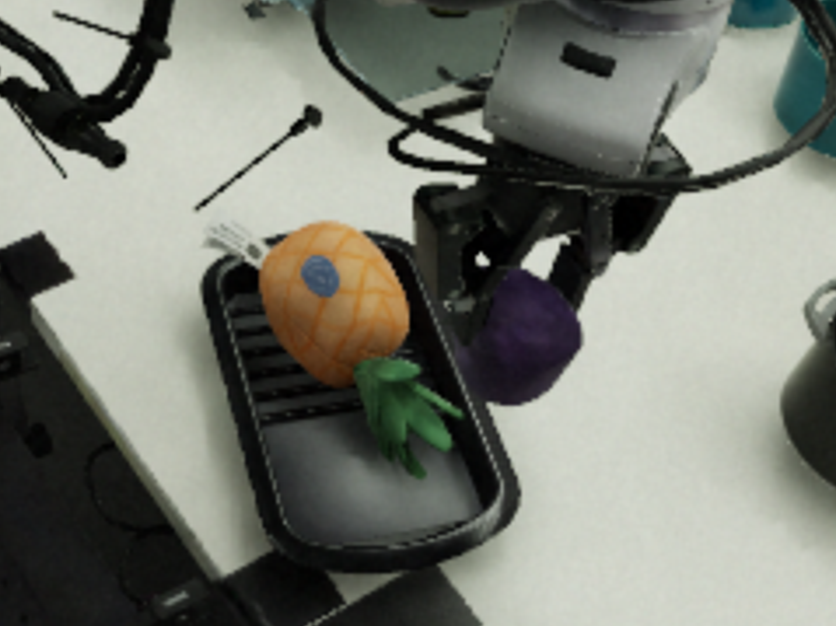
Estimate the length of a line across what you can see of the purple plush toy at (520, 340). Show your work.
Real size ≈ 6.7 cm
Opposite edges: (478, 394), (559, 292)
Apparent size = sqrt((559 - 478)^2 + (394 - 292)^2) = 130 px
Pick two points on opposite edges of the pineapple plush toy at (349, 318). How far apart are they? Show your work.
Real size ≈ 8.0 cm
Opposite edges: (297, 362), (398, 278)
Apparent size = sqrt((398 - 297)^2 + (362 - 278)^2) = 131 px
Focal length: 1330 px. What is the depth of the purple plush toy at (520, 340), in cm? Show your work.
Depth = focal length * real size / apparent size = 1330 * 6.7 / 130 = 68.5 cm
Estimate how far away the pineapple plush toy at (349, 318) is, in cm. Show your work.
Depth = focal length * real size / apparent size = 1330 * 8.0 / 131 = 81.2 cm
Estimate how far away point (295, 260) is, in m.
0.81
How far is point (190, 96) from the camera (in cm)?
101.0
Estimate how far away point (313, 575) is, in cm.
75.0
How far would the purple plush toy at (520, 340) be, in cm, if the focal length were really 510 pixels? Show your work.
Depth = focal length * real size / apparent size = 510 * 6.7 / 130 = 26.3 cm
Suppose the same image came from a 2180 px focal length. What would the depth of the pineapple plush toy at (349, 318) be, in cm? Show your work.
Depth = focal length * real size / apparent size = 2180 * 8.0 / 131 = 133.1 cm
